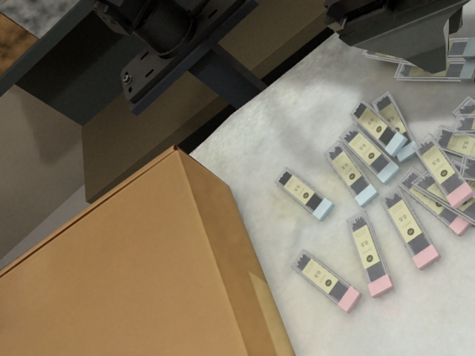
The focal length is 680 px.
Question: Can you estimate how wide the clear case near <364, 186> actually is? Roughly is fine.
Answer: 2cm.

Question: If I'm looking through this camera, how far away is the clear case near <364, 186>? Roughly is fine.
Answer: 56cm.

